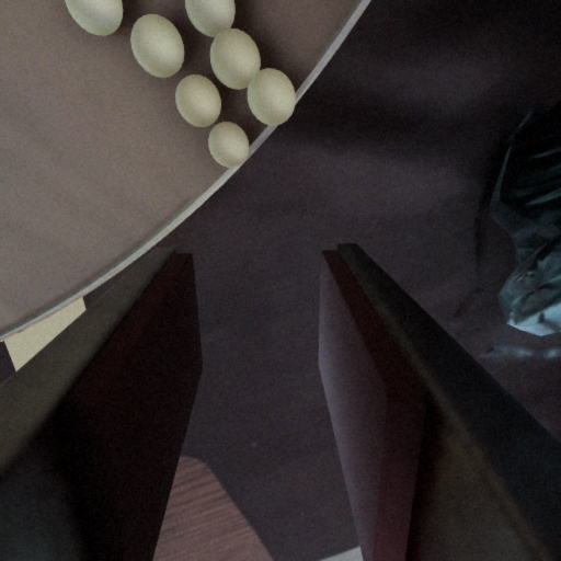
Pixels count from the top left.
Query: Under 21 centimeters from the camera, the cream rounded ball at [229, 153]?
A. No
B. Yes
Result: B.
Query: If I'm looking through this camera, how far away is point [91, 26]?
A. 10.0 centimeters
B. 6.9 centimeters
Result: A.
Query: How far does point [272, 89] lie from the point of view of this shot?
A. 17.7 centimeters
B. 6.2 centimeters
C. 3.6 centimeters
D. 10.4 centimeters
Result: D.
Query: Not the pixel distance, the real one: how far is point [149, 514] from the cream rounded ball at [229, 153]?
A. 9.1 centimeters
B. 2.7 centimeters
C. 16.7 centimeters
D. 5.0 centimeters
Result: A.
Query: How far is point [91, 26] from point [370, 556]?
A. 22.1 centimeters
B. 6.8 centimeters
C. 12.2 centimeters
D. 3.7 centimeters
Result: C.
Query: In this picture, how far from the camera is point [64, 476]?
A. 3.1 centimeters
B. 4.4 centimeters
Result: A.
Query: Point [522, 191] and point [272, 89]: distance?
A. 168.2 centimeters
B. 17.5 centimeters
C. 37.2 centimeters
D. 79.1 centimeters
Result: C.
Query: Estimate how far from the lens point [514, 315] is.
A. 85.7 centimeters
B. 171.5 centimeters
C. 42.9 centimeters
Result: C.
